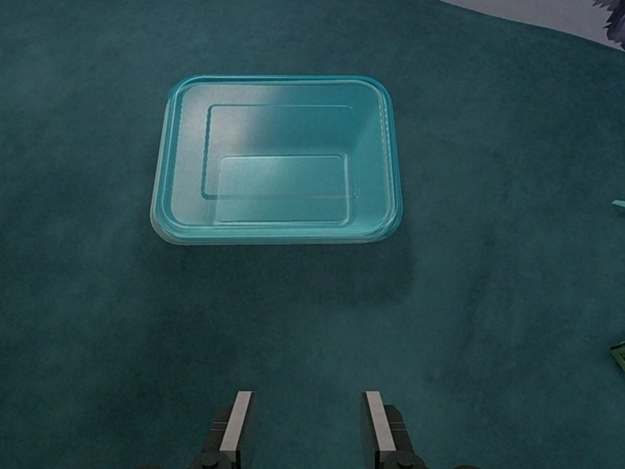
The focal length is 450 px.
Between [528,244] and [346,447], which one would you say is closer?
[346,447]

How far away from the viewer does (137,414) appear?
0.267 meters

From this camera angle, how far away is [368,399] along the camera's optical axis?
0.171 metres

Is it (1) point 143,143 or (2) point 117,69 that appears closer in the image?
(1) point 143,143

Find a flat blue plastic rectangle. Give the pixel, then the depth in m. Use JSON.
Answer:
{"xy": [292, 151], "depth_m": 0.273}

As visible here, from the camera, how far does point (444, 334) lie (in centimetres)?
28.2

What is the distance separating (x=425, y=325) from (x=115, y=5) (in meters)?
0.372

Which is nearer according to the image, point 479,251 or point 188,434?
point 188,434

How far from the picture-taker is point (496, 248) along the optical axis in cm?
30.3

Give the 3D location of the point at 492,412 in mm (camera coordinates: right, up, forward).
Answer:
(105, -104, 264)

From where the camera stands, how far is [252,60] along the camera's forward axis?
0.370 meters

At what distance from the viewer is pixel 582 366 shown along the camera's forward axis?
273mm

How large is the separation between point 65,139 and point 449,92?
29.7 cm

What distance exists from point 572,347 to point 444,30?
10.41 inches

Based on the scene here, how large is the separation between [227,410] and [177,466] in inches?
4.57

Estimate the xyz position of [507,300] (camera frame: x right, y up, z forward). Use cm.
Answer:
(12.4, -4.2, 28.9)

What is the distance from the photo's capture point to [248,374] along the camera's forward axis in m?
0.275

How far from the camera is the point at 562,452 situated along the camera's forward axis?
0.837 feet
